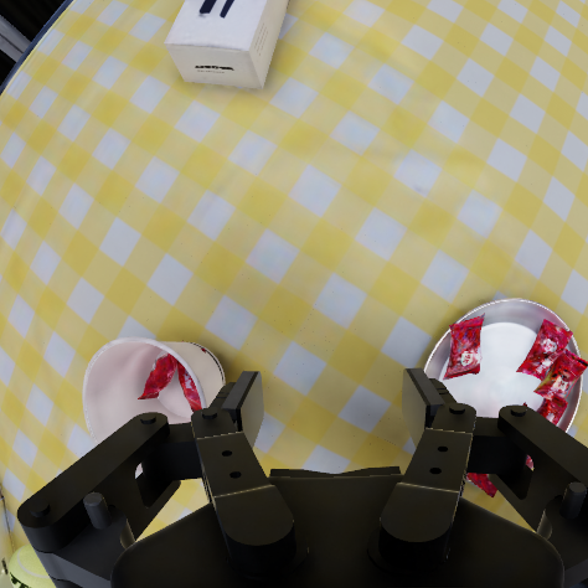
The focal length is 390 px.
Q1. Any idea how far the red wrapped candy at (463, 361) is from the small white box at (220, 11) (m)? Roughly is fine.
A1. Approx. 0.30 m.

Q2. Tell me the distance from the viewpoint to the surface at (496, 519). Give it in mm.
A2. Approx. 60 mm.

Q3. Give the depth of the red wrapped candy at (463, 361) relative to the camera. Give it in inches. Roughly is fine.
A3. Approx. 9 in.

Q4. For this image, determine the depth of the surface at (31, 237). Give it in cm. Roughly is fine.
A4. Approx. 28 cm.

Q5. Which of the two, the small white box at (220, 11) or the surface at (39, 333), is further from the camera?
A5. The surface at (39, 333).

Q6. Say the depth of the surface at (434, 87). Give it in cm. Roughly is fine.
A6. Approx. 26 cm.

